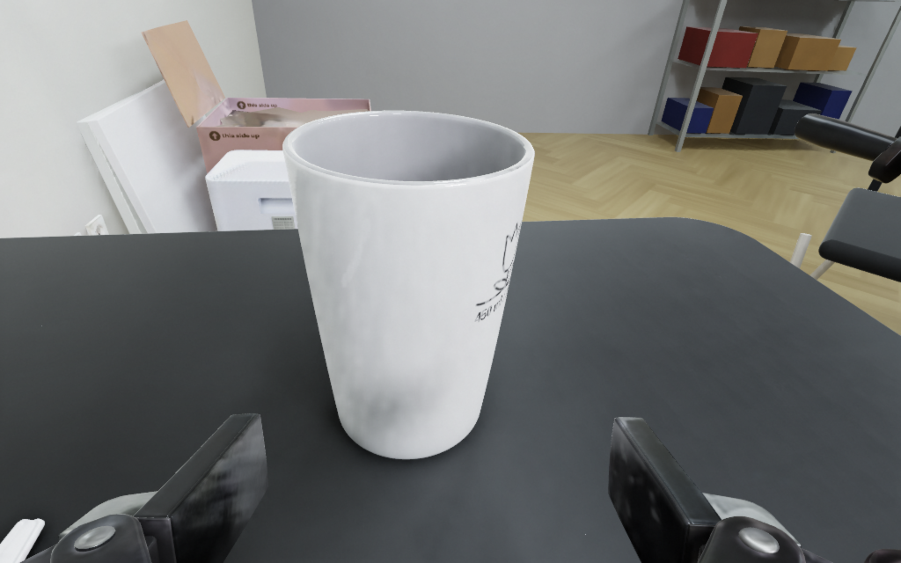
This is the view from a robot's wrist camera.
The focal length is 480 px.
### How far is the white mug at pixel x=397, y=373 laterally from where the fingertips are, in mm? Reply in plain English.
The left-right offset of the white mug at pixel x=397, y=373 with respect to the end effector is 15 millimetres left.

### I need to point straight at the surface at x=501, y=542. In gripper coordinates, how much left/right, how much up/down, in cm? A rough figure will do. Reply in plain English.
Aligning the claw with the surface at x=501, y=542 in the tool frame takes 2 centimetres right and 6 centimetres down.

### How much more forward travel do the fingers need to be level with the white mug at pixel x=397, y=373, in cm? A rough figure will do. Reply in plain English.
The approach depth from the fingertips to the white mug at pixel x=397, y=373 is about 4 centimetres.

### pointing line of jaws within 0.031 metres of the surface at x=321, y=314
Nope

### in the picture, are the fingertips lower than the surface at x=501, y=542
Nope.

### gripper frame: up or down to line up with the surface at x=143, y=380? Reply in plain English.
To aim directly at the surface at x=143, y=380, the end effector must shift, in its own frame, down.

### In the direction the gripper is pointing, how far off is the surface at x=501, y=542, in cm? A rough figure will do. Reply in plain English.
Along the tool axis, the surface at x=501, y=542 sits beyond the tool tip by 3 centimetres.

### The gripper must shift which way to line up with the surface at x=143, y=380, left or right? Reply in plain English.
To bring the tool in line with the surface at x=143, y=380, nudge it left.

